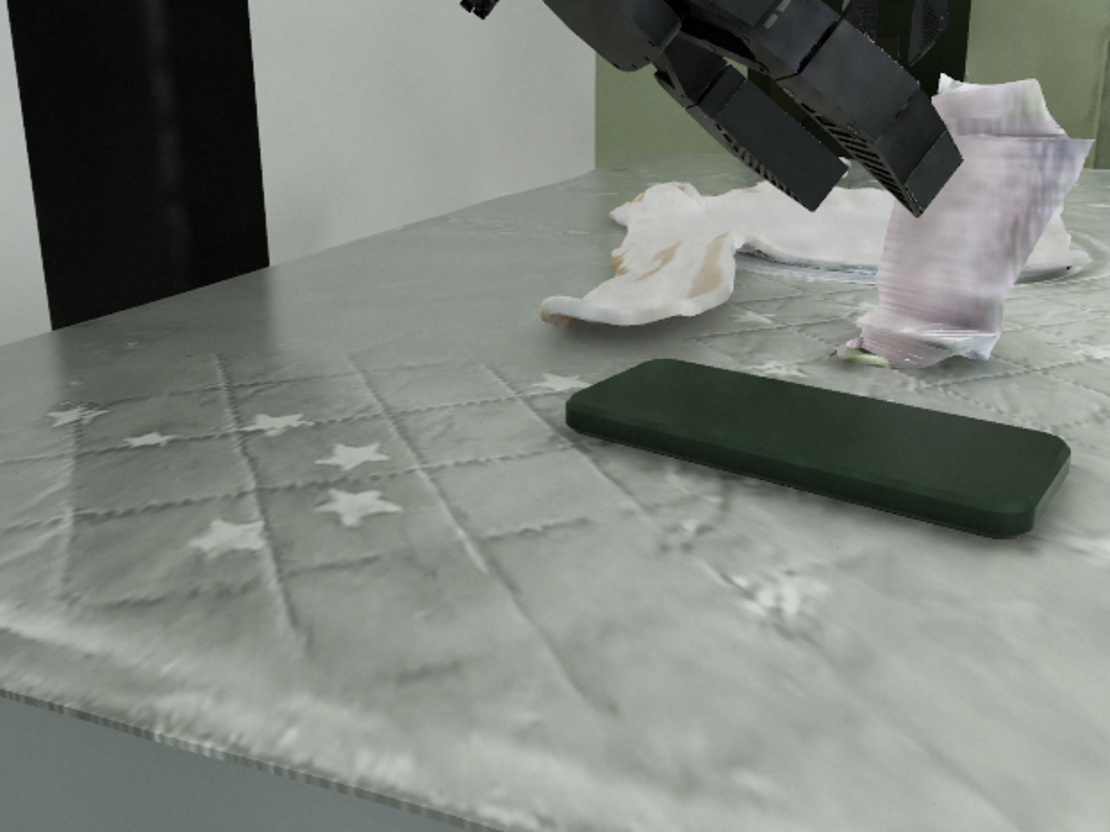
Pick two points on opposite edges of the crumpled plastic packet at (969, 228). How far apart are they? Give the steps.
Real size ≈ 13.2 cm
Endpoints: (914, 369), (1029, 78)
Size in pixels = √((1029 - 914)² + (369 - 78)²) = 313 px
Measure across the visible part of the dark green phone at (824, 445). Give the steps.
Real size ≈ 15.7 cm
Endpoints: (571, 395), (1056, 492)
Size in pixels = √((1056 - 571)² + (492 - 395)²) = 495 px
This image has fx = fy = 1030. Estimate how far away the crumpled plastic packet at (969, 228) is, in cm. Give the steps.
Distance = focal length · real size / size in pixels = 1030 · 13.2 / 313 = 43.4 cm
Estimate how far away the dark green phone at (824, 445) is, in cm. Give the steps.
Distance = focal length · real size / size in pixels = 1030 · 15.7 / 495 = 32.7 cm
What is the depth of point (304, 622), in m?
0.236
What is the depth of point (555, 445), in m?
0.343
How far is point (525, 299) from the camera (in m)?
0.542
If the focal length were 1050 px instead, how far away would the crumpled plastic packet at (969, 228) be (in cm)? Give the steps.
Distance = focal length · real size / size in pixels = 1050 · 13.2 / 313 = 44.3 cm
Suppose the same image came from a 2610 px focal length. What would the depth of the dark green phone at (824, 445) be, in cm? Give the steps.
Distance = focal length · real size / size in pixels = 2610 · 15.7 / 495 = 82.8 cm
